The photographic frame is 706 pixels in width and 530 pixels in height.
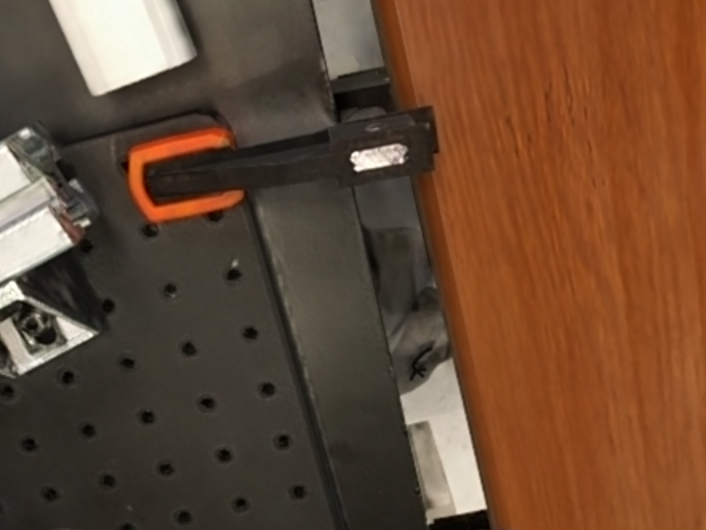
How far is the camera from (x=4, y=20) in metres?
0.28

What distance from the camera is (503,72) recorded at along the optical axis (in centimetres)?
28.1

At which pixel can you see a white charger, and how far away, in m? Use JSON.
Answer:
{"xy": [127, 36], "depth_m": 0.262}

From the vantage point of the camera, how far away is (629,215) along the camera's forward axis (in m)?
0.30

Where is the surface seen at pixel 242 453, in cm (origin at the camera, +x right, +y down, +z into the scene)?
(-4.7, 7.9, 33.4)

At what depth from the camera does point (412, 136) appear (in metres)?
0.26

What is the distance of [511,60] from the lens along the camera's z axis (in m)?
0.28

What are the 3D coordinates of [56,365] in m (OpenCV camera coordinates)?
(-0.119, 0.040, 0.314)

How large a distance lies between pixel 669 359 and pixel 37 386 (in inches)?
9.92

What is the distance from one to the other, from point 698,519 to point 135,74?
29.4cm

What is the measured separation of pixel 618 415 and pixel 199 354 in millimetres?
171

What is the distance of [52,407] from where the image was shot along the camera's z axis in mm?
321

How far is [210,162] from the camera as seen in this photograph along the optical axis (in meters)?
0.28

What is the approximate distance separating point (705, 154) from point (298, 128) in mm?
148

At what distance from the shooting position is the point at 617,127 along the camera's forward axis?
11.48 inches

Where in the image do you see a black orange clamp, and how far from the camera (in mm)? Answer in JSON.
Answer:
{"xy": [386, 136], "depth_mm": 259}
